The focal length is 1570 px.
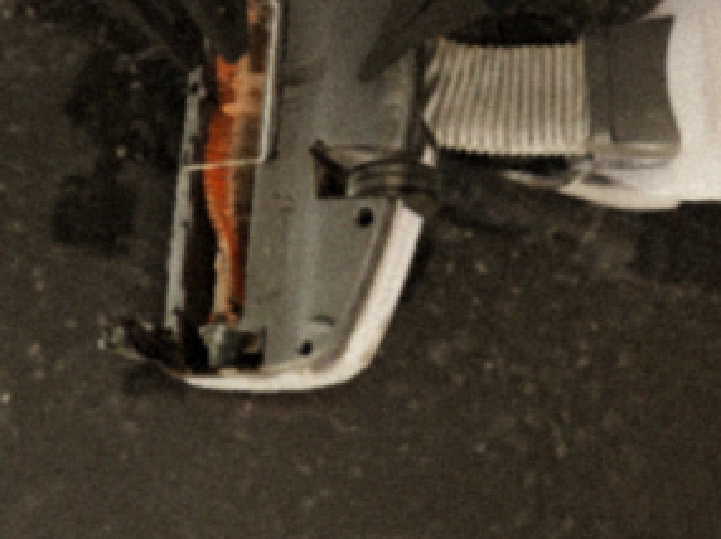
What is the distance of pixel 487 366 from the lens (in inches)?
28.01

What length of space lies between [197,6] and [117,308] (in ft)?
0.524

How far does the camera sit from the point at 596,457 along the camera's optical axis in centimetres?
70.5

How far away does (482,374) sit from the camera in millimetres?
711

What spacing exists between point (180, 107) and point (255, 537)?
0.202 metres

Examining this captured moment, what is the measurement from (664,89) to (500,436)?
0.553ft

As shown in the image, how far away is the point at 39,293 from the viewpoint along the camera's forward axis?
2.318 feet

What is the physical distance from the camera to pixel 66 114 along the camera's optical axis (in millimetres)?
728

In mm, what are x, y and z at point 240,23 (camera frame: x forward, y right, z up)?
(641, -49, 101)

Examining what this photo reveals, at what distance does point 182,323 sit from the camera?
2.238 ft

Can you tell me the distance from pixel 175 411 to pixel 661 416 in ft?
0.711

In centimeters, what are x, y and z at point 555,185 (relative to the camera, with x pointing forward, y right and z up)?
(69.0, 8.5, 3.7)

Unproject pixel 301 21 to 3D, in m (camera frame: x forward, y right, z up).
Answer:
(0.685, -0.026, 0.109)

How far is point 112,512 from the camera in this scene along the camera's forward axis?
2.247 feet

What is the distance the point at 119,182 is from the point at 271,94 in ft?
0.295

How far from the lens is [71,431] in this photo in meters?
0.692

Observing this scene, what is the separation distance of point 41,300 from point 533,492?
9.26 inches

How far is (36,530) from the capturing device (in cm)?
68.1
